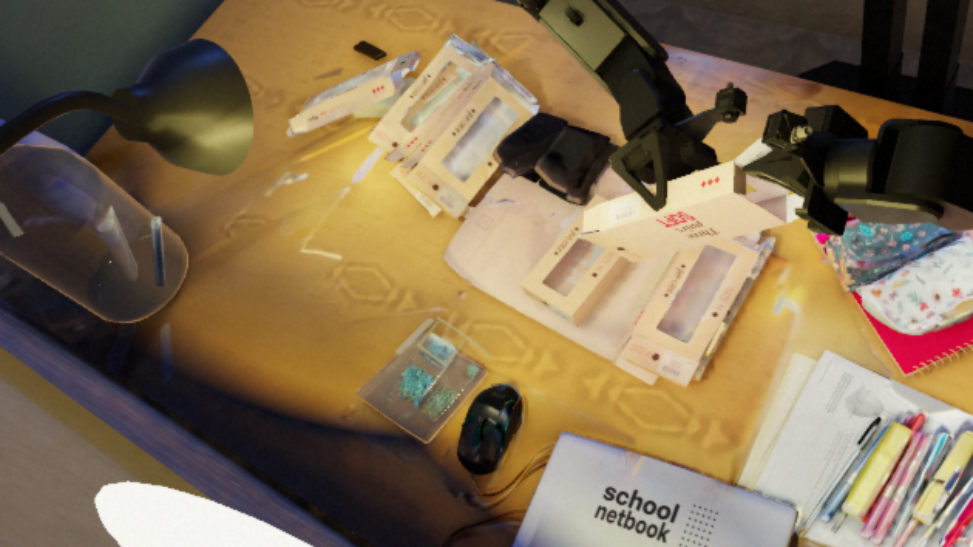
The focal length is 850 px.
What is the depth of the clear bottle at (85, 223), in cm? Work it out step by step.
True size ≈ 17.8 cm
Edge pixels: (47, 284), (112, 181)
Size in the image = √((112 − 47)² + (284 − 181)²) = 122 px
Distance from the camera = focal length × true size ÷ size in the image = 850 × 17.8 ÷ 122 = 124.0 cm
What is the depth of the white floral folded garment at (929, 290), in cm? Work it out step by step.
True size ≈ 8.3 cm
Edge pixels: (915, 259), (945, 324)
Size in the image = √((945 − 915)² + (324 − 259)²) = 72 px
Distance from the camera = focal length × true size ÷ size in the image = 850 × 8.3 ÷ 72 = 98.0 cm
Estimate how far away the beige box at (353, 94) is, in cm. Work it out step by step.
True size ≈ 23.7 cm
Edge pixels: (289, 123), (416, 66)
Size in the image = √((416 − 289)² + (123 − 66)²) = 139 px
Distance from the camera = focal length × true size ÷ size in the image = 850 × 23.7 ÷ 139 = 144.9 cm
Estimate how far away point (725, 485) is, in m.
1.000
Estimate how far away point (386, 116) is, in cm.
136.0
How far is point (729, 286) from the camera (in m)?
1.092
